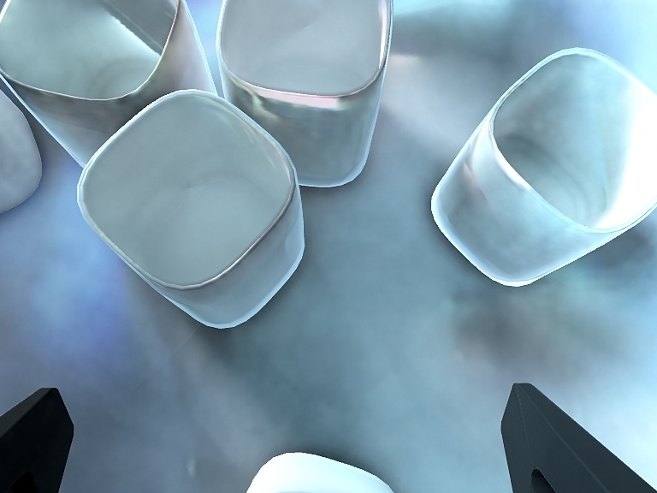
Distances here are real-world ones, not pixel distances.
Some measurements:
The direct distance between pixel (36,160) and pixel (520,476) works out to 28.1cm.
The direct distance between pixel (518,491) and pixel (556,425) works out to 2.1cm.
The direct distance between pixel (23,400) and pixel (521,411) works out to 9.2cm.
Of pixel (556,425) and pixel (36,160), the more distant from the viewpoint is pixel (36,160).
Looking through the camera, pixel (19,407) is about 9.0cm away.
